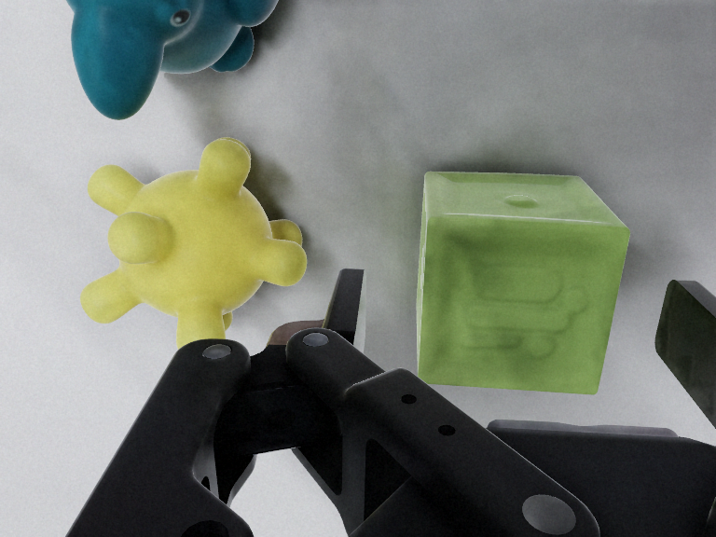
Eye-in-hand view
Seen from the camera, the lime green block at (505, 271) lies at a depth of 161 mm.
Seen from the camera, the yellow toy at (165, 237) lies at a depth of 164 mm.
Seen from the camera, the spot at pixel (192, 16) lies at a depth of 147 mm.
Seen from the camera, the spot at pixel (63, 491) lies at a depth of 285 mm.
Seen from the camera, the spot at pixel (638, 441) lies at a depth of 89 mm.
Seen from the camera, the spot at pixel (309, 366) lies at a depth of 105 mm.
